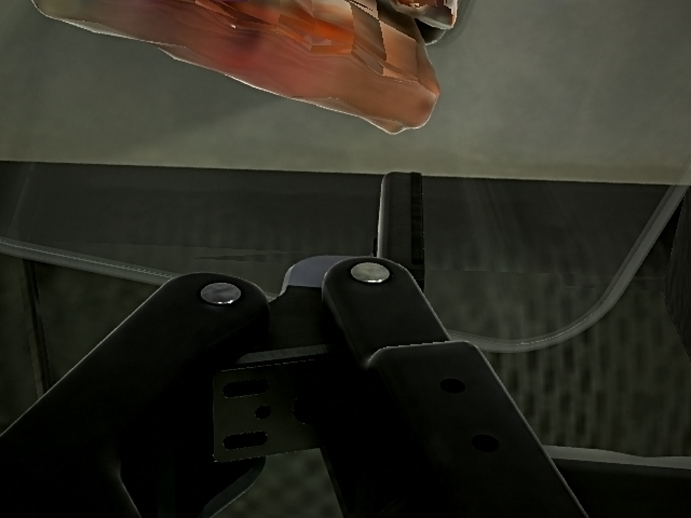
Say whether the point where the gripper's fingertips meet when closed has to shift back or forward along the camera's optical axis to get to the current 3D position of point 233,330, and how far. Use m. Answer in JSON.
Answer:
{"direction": "back", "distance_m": 0.057}

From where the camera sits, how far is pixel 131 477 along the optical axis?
100mm

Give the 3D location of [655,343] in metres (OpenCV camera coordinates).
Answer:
(0.156, 0.042, 0.503)

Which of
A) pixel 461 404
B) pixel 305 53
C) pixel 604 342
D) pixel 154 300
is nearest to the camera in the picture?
pixel 461 404

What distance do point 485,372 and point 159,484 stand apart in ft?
0.12

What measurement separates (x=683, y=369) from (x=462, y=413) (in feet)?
1.46

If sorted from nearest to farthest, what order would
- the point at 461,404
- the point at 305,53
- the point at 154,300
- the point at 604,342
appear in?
the point at 461,404, the point at 154,300, the point at 305,53, the point at 604,342

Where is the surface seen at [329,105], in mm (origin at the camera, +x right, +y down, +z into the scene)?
(-4, -44, 282)

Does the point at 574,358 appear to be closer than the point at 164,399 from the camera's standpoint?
No

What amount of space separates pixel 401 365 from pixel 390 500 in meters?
0.02

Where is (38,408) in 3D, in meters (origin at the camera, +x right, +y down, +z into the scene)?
(-0.031, 0.015, 0.100)

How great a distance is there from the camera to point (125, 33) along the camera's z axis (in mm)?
262

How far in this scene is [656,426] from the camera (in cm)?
52.1

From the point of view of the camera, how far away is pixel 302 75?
0.27 m

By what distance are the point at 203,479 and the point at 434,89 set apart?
18.2 cm

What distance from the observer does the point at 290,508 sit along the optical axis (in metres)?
0.58

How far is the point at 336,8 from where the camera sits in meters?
0.28

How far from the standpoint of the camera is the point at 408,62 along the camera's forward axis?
283 millimetres

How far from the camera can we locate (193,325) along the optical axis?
115 millimetres

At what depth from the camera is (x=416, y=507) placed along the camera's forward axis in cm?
9.3

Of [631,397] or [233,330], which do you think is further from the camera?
[631,397]

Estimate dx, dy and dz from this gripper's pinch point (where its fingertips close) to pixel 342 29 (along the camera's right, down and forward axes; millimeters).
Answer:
(-35, -57, 101)

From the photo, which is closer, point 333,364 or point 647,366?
point 333,364

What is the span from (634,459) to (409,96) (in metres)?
0.19

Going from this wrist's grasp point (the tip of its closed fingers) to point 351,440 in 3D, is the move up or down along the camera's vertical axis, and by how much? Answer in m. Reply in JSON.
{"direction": "down", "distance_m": 0.030}

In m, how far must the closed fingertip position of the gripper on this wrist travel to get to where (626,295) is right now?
0.34
